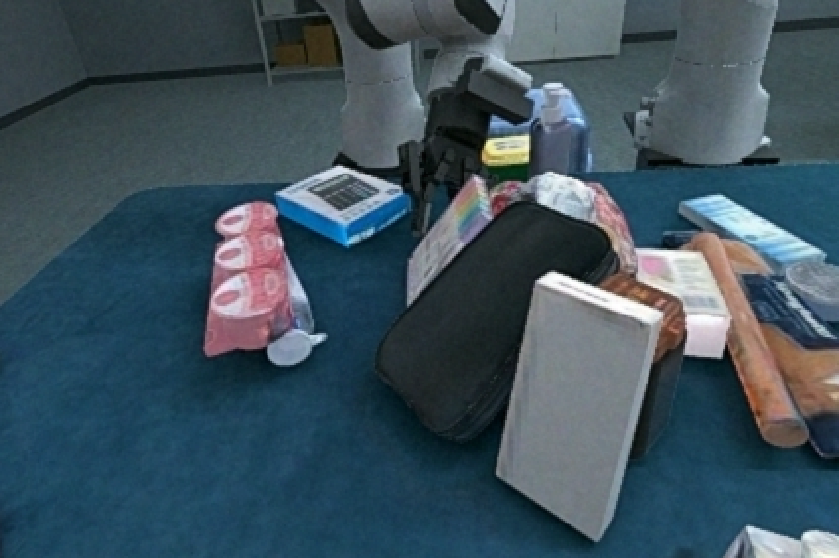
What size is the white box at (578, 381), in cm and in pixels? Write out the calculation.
True size ≈ 15.5 cm
Edges: (546, 508), (602, 290)
Apparent size = √((602 − 546)² + (508 − 290)²) = 225 px
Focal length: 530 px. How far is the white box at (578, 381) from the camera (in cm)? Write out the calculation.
Distance from the camera = focal length × true size / apparent size = 530 × 15.5 / 225 = 36.5 cm
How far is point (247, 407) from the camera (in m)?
0.478
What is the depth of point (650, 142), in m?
0.818
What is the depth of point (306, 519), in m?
0.381
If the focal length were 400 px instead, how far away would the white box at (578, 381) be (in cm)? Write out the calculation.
Distance from the camera = focal length × true size / apparent size = 400 × 15.5 / 225 = 27.6 cm
